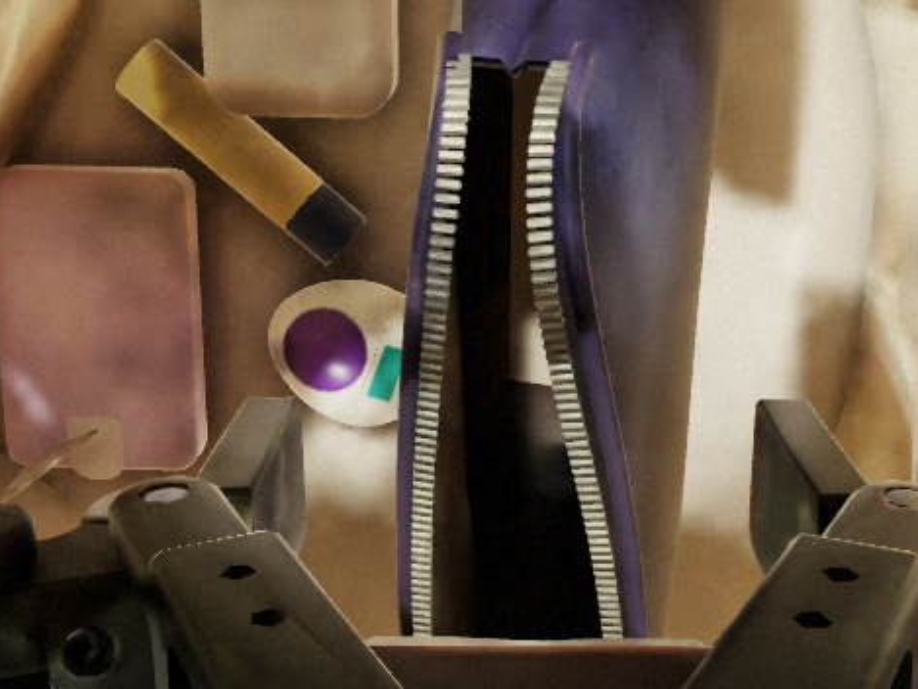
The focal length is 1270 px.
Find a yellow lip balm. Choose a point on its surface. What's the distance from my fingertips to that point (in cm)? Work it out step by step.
Where the fingertips would meet: pixel (528, 451), depth: about 18.4 cm
Yellow lip balm: pixel (204, 130), depth: about 30.8 cm
Forward = object depth - fingertip depth = 30.8 - 18.4 = 12.4 cm
Right of the fingertips: about -7.7 cm
Down from the fingertips: about -6.8 cm
Distance = sqrt(forward^2 + right^2 + down^2) = sqrt(12.4^2 + (-7.7)^2 + (-6.8)^2) = 16.1 cm
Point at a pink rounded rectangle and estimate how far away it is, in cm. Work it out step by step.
Location: (77, 253)
Edge pixels: (88, 166), (103, 479)
Apparent span = sqrt((103 - 88)^2 + (479 - 166)^2) = 313 px
Real span: about 8.0 cm
Depth = focal length * real span / apparent span = 1270 * 8.0 / 313 = 32.5 cm
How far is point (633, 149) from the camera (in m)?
0.179
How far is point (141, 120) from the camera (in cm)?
32.5
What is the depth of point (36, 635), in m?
0.127
